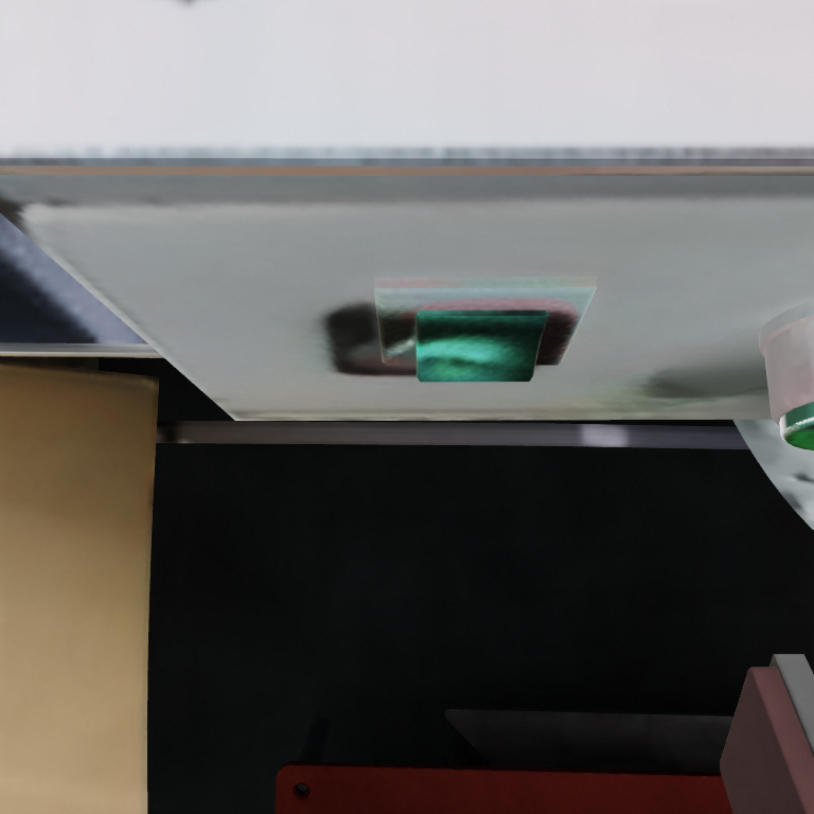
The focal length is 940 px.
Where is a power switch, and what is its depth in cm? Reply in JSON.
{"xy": [446, 340], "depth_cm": 13.5}
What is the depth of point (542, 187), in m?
0.100
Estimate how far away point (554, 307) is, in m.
0.127
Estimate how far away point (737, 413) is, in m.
0.188
